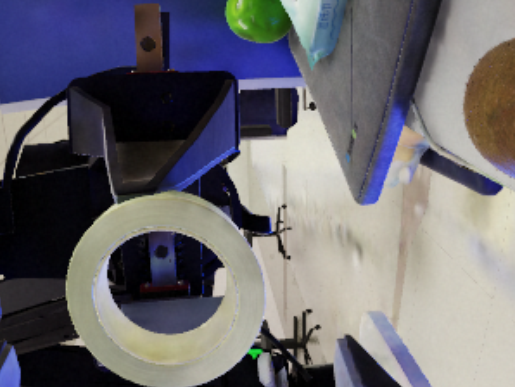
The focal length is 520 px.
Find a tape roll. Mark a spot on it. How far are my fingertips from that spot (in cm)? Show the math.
Where the fingertips would meet: pixel (173, 364), depth ~ 10.9 cm
Tape roll: pixel (244, 298), depth ~ 11.5 cm
Ahead = object depth - fingertip depth = 11.5 - 10.9 = 0.6 cm
Right of the fingertips ~ 1.6 cm
Down from the fingertips ~ -1.4 cm
Straight-line distance = sqrt(ahead**2 + right**2 + down**2) = sqrt(0.6**2 + 1.6**2 + (-1.4)**2) = 2.2 cm
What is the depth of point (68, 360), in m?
0.46
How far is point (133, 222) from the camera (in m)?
0.11
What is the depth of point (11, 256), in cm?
21.9
